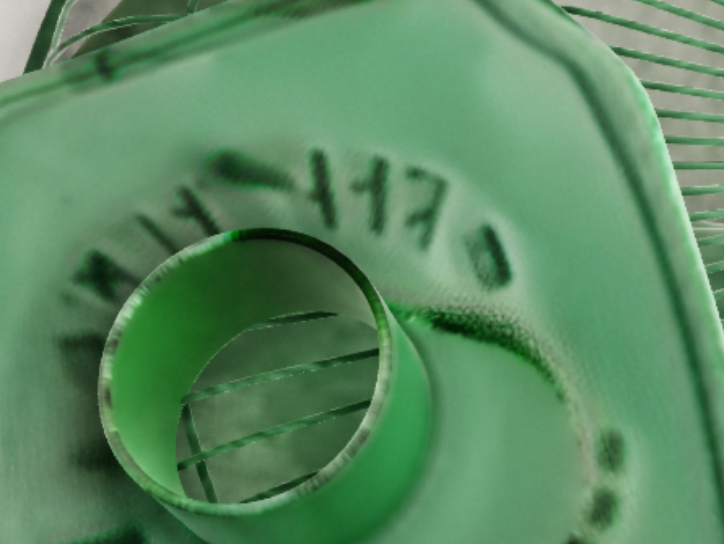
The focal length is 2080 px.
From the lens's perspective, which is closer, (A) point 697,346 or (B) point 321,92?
(A) point 697,346

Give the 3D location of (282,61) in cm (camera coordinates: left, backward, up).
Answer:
(1.2, -32.1, 3.3)

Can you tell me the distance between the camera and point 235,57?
1.062 ft

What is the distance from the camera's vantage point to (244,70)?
1.058 ft

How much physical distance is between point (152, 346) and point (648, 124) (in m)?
0.08

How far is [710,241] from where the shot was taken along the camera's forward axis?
302 millimetres

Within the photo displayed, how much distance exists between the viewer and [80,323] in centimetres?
31.5

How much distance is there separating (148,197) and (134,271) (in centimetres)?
1.2

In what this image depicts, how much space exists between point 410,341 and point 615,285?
31 millimetres

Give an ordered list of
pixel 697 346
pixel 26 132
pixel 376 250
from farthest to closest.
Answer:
pixel 26 132 > pixel 376 250 > pixel 697 346

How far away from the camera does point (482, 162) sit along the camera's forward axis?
1.003 ft

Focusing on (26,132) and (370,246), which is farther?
(26,132)

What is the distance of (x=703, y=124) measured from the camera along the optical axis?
14.80 inches

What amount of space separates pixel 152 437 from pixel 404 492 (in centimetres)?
3.8

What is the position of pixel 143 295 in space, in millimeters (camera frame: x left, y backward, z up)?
(30, -289, -3)

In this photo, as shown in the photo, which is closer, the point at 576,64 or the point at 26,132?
the point at 576,64

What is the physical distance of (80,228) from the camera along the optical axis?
1.050 ft

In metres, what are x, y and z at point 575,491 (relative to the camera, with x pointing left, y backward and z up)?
(-0.029, -0.286, -0.030)

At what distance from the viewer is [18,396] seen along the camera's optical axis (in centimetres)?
31.2

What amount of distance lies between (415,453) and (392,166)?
46mm

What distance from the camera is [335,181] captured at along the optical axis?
31.2cm

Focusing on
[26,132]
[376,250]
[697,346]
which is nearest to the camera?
[697,346]

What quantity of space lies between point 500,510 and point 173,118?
0.08 m
